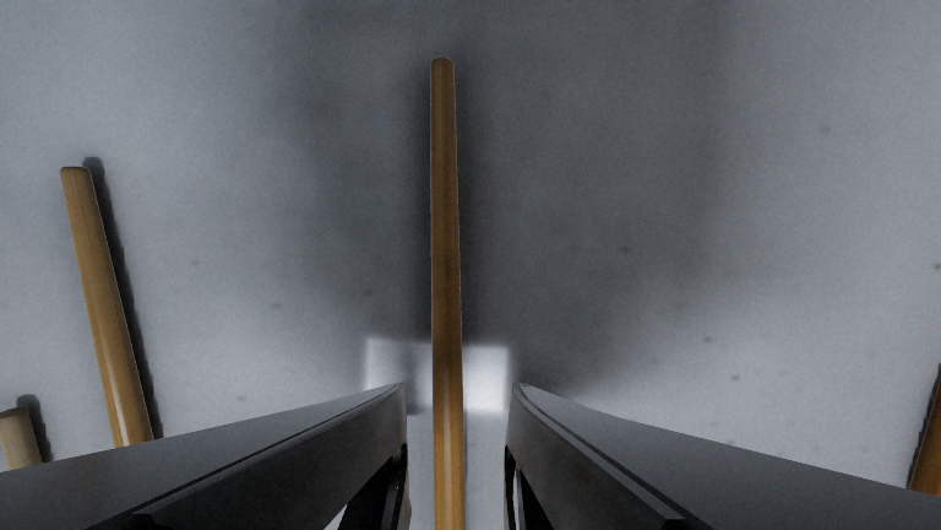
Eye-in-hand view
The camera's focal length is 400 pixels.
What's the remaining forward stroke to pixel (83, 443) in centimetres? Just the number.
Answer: 0.9
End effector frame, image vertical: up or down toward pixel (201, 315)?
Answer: up
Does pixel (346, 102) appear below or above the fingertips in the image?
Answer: above
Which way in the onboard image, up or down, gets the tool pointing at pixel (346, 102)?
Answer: up
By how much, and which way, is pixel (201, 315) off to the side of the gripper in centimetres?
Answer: 5.2 to the left
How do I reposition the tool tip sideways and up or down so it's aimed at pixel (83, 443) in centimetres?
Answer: 8.2 to the left, 1.2 down
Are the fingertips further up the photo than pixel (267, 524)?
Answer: yes
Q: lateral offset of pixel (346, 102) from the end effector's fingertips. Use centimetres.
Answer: 2.0 to the left
